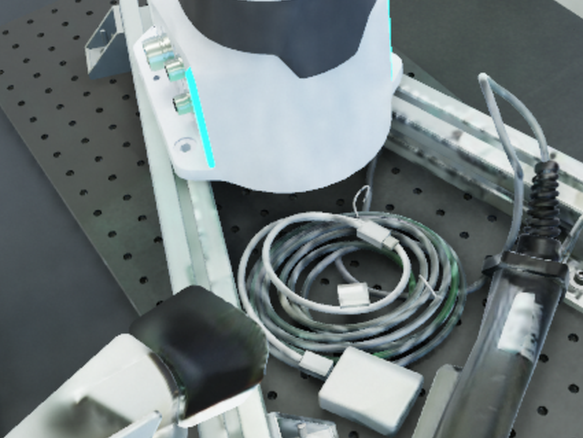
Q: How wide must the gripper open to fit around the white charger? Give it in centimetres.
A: I'd say 5 cm.
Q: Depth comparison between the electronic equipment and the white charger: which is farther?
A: The white charger, by depth.
